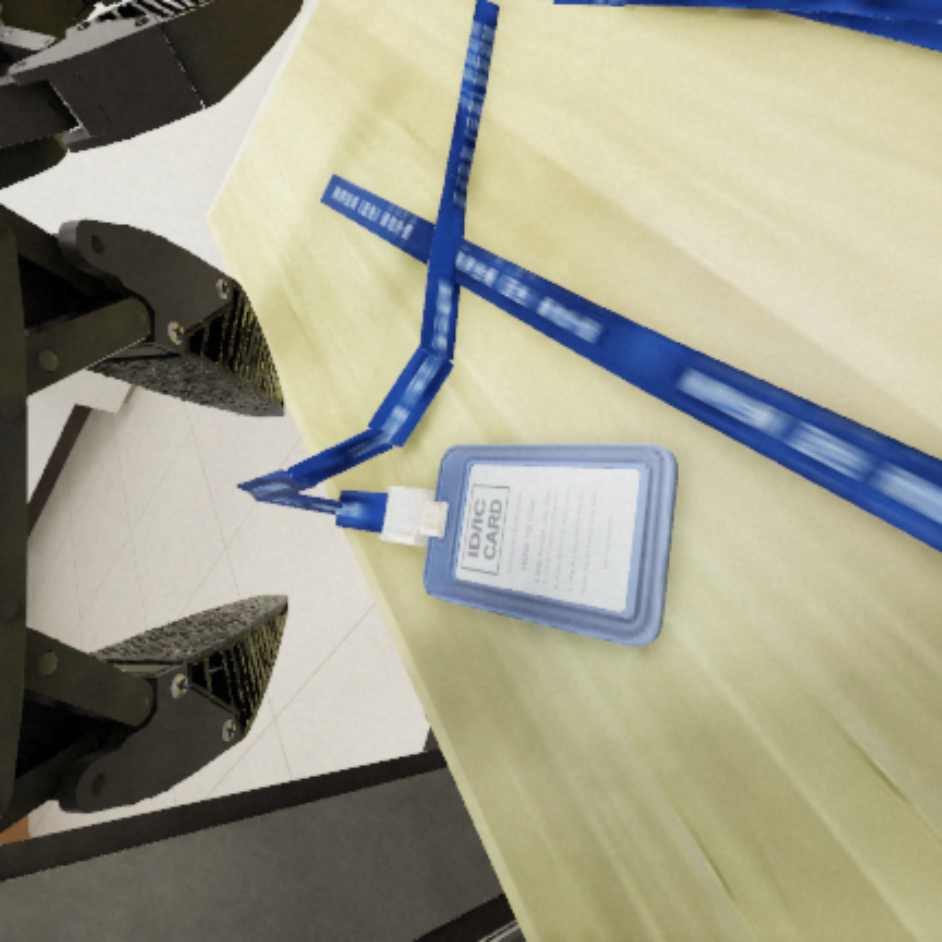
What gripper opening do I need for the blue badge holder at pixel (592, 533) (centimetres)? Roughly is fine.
7 cm.

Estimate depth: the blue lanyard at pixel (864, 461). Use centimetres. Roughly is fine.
16 cm.

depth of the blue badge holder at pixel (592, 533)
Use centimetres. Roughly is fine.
22 cm.

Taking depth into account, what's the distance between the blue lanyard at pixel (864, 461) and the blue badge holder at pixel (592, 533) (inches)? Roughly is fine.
3 in.

